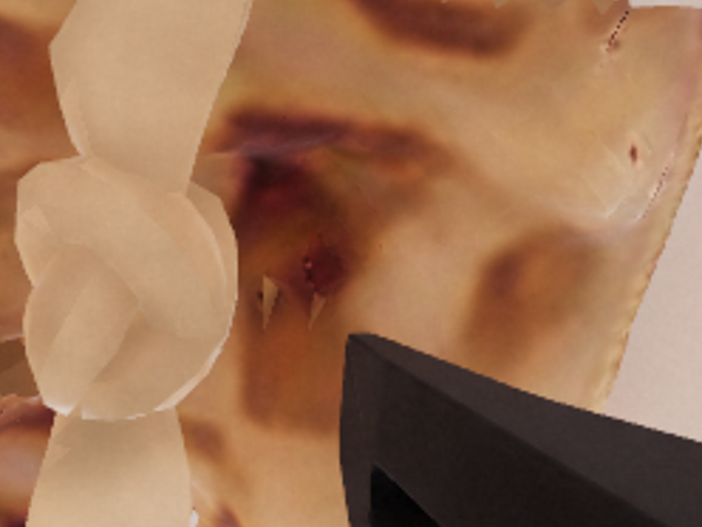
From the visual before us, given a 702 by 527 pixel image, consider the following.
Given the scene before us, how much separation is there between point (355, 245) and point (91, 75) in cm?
5.2

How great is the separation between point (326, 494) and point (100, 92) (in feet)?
0.198

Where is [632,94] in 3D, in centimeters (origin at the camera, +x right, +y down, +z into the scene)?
(3.1, -1.9, 13.5)

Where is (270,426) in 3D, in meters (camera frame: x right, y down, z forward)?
(-0.010, 0.020, 0.142)

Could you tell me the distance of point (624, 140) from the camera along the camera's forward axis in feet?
0.420

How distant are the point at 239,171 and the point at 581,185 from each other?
41 millimetres

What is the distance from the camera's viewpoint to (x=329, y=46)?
12.1cm

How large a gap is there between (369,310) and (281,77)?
38 mm

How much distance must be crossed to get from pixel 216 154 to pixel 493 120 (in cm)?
3.1

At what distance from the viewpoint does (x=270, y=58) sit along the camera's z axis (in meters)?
0.119

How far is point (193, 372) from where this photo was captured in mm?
113

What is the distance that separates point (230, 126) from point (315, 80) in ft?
0.034

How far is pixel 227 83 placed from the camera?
0.388ft

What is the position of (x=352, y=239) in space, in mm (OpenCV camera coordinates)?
(0, -3, 147)

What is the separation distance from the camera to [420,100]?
12.9cm

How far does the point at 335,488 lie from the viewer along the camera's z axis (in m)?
0.141

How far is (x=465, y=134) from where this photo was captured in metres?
0.131

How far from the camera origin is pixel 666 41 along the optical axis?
137mm
